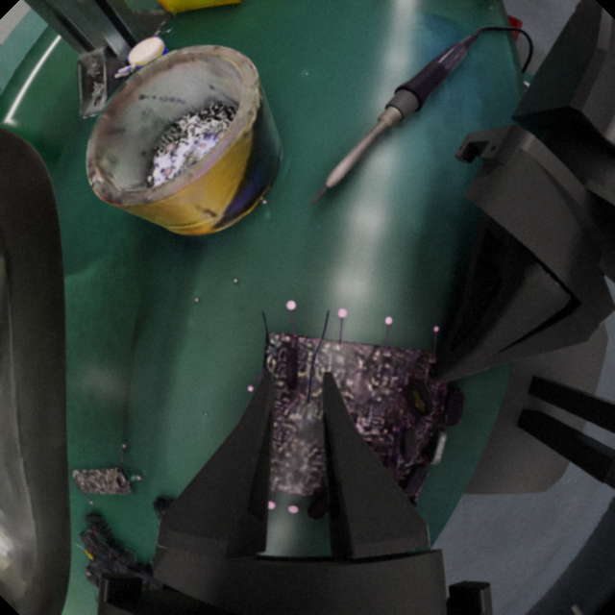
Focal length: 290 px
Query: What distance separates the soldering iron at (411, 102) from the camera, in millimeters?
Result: approximately 127mm
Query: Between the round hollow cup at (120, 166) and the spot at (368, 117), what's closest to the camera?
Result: the round hollow cup at (120, 166)
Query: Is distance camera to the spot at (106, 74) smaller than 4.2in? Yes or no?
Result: no
